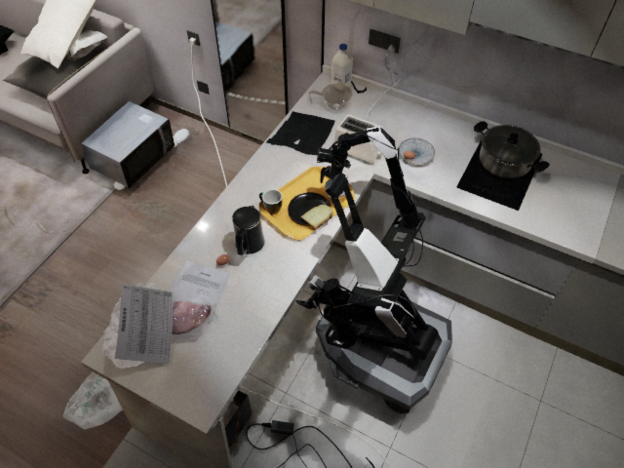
Question: From the bread slice at [311, 218], how far is the spot at [308, 312]? Give it in m. Leave out the unit.
Answer: 0.88

Question: How far are the black cloth at [305, 124] and the cookware at [506, 146] from each other? Give it in m. Leave out the unit.
Answer: 1.03

Question: Looking at this photo, what's the depth of the cookware at [506, 146]? Give it in m. Leave out the unit.
Answer: 2.85

